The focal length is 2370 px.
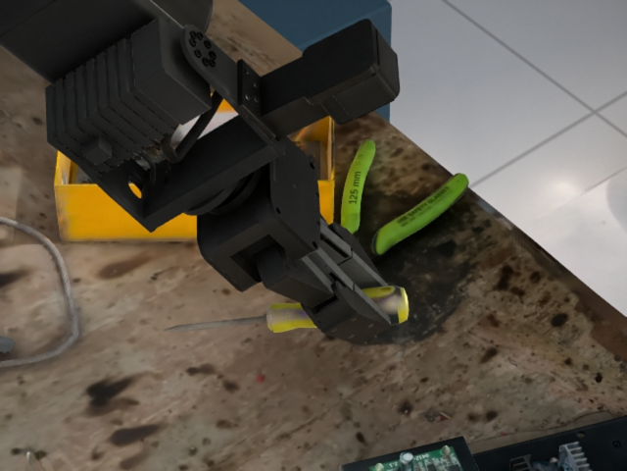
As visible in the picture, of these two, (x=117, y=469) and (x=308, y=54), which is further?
(x=117, y=469)

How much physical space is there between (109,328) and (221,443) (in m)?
0.118

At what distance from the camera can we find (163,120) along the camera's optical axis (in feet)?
4.264

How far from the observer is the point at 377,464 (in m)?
1.363

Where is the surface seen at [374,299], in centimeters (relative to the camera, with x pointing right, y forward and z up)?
(3.7, 142.3, -3.9)

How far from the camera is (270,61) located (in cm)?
169.9

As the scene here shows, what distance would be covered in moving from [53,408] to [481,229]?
316 mm

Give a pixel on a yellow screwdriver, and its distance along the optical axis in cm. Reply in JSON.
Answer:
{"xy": [276, 317], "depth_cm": 142.8}

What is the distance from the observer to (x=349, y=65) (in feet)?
4.234

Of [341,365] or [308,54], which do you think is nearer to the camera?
[308,54]

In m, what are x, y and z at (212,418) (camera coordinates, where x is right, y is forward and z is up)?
(-0.063, 1.477, -0.114)

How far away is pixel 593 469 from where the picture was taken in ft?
4.678

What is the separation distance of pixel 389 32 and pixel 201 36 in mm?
1305

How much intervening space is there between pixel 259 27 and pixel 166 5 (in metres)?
0.377

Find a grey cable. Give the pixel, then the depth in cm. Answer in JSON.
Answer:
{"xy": [75, 328], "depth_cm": 151.9}

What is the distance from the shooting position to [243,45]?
5.611ft

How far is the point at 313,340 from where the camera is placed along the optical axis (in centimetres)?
152.1

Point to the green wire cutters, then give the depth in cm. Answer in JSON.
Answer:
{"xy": [454, 187], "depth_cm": 159.7}

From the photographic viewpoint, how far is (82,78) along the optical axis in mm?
1313

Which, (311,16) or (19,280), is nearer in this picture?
(19,280)
